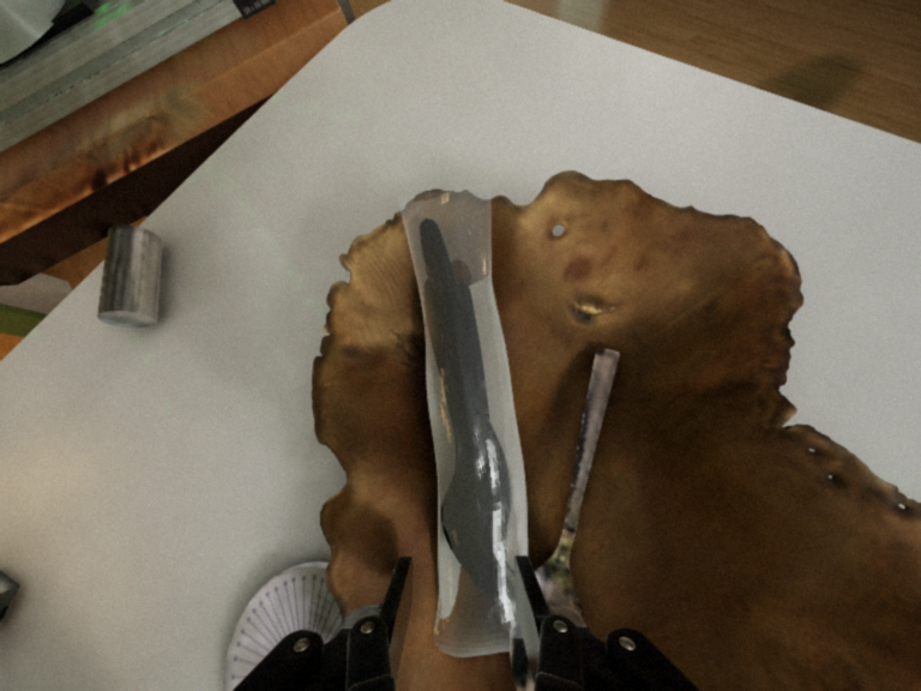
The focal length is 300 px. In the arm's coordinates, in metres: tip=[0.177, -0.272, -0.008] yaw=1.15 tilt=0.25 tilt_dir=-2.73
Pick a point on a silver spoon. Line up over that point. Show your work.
Silver spoon: at (602, 370)
Spot straight below the gripper: (468, 560)
Error right in the picture ≈ 0.076 m
Error up in the picture ≈ 0.097 m
Picture right, in the arm's axes = (cos(yaw), sin(yaw)) = (cos(1.15), sin(1.15)) = (0.408, 0.913)
Picture up, in the arm's axes = (-sin(yaw), cos(yaw)) = (-0.913, 0.408)
Move = error right × picture right + error up × picture up = 0.076 × (0.408, 0.913) + 0.097 × (-0.913, 0.408) = (-0.058, 0.109) m
Target = tip + move = (0.177, -0.272) + (-0.058, 0.109) = (0.119, -0.163) m
Length of the move = √((-0.058)² + 0.109²) = 0.123 m
Already lined up (within 0.02 m)? 0.123 ≥ 0.02, so no
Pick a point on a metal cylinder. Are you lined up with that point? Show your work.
Metal cylinder: at (125, 242)
Spot straight below the gripper: (468, 560)
Error right in the picture ≈ -0.281 m
Error up in the picture ≈ 0.214 m
Picture right, in the arm's axes = (cos(yaw), sin(yaw)) = (cos(1.15), sin(1.15)) = (0.408, 0.913)
Picture up, in the arm's axes = (-sin(yaw), cos(yaw)) = (-0.913, 0.408)
Move = error right × picture right + error up × picture up = -0.281 × (0.408, 0.913) + 0.214 × (-0.913, 0.408) = (-0.310, -0.169) m
Target = tip + move = (0.177, -0.272) + (-0.310, -0.169) = (-0.133, -0.441) m
Length of the move = √((-0.310)² + (-0.169)²) = 0.353 m
Lined up (within 0.02 m)? 0.353 ≥ 0.02, so no
